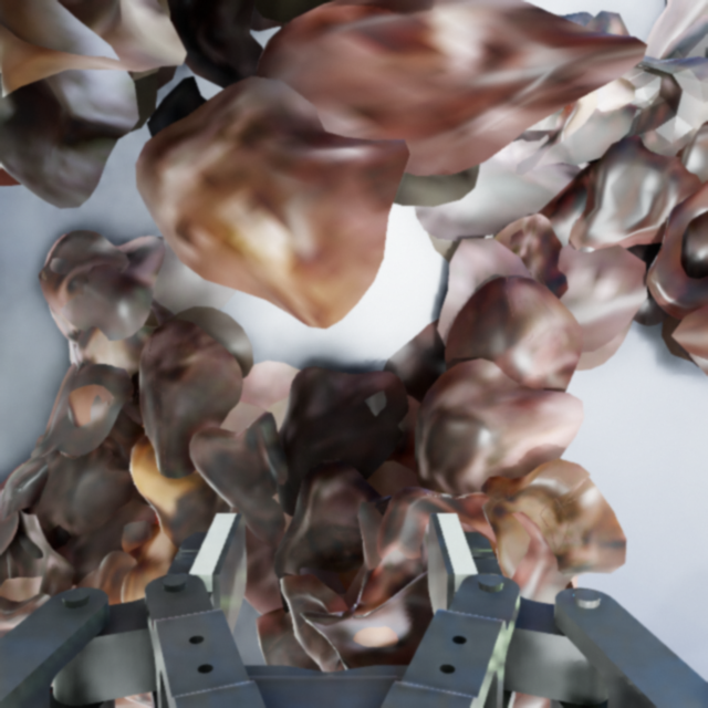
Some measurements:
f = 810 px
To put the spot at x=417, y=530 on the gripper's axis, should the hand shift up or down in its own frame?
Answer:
Down.
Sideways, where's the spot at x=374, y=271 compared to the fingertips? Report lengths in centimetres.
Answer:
1.0 cm right.
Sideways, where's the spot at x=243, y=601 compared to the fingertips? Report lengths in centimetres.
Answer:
4.4 cm left.
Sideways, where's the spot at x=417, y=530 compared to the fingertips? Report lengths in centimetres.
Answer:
2.4 cm right.
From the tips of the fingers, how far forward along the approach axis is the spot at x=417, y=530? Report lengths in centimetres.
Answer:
4.1 cm.
